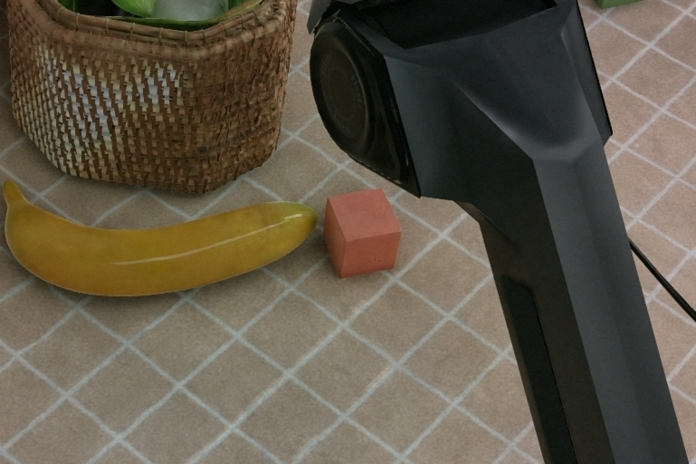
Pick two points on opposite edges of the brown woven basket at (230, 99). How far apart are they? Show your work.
True size ≈ 16.6 cm
Opposite edges: (11, 96), (284, 96)
Apparent size = 284 − 11 = 273 px
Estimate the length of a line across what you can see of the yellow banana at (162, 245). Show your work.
True size ≈ 16.0 cm
Opposite edges: (5, 234), (285, 255)
Apparent size = √((285 − 5)² + (255 − 234)²) = 281 px
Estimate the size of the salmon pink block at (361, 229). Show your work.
True size ≈ 4.8 cm
Opposite edges: (354, 192), (370, 272)
Apparent size = √((370 − 354)² + (272 − 192)²) = 82 px
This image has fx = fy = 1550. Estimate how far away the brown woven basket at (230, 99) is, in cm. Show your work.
Distance = focal length × true size / apparent size = 1550 × 16.6 / 273 = 94.2 cm
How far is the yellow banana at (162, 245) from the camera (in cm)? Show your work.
Distance = focal length × true size / apparent size = 1550 × 16.0 / 281 = 88.3 cm
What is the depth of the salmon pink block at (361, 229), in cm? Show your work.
Distance = focal length × true size / apparent size = 1550 × 4.8 / 82 = 90.7 cm
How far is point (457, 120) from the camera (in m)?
0.580
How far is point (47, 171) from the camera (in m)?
0.944
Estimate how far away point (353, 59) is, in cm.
59.5
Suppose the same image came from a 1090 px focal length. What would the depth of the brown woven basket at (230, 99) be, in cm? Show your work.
Distance = focal length × true size / apparent size = 1090 × 16.6 / 273 = 66.3 cm
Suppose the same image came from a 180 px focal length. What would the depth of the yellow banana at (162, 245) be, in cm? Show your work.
Distance = focal length × true size / apparent size = 180 × 16.0 / 281 = 10.2 cm
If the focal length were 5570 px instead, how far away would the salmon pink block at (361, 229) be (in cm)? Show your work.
Distance = focal length × true size / apparent size = 5570 × 4.8 / 82 = 326.0 cm
